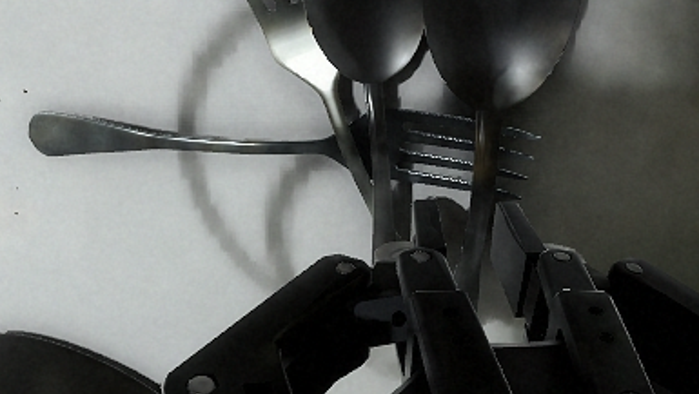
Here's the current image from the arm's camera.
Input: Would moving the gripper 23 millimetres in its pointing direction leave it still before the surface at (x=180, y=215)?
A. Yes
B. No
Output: B
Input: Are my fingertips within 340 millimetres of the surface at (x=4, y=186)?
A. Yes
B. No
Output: A
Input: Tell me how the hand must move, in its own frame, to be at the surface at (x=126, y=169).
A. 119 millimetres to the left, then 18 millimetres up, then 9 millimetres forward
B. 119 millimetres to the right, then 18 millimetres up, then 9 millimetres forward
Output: A
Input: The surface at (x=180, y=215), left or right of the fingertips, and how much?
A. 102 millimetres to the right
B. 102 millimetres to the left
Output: B
